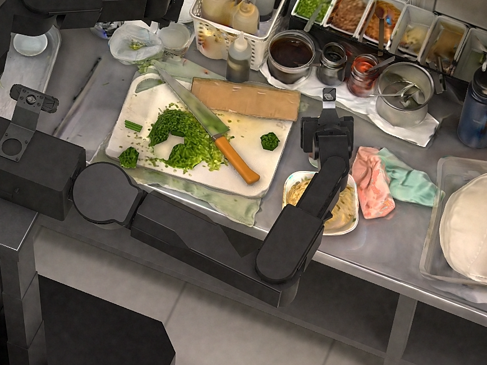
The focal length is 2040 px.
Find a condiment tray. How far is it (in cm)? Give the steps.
Location: (460, 28)
Opposite edges: (427, 38), (458, 52)
Size in pixels = √((458 − 427)² + (52 − 38)²) = 34 px
Real size ≈ 7.5 cm
Distance from the camera = focal length × real size / size in pixels = 2040 × 7.5 / 34 = 450.0 cm
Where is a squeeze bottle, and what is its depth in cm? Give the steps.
Location: (235, 74)
Opposite edges: (227, 55), (251, 58)
Size in pixels = √((251 − 227)² + (58 − 55)²) = 24 px
Real size ≈ 5.0 cm
Distance from the camera = focal length × real size / size in pixels = 2040 × 5.0 / 24 = 425.0 cm
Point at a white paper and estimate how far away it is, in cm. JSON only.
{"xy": [410, 134], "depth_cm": 438.4}
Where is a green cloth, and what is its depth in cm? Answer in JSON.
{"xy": [412, 182], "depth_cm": 430.6}
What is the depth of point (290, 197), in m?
4.25
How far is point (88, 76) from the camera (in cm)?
445.0
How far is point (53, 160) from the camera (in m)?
3.95
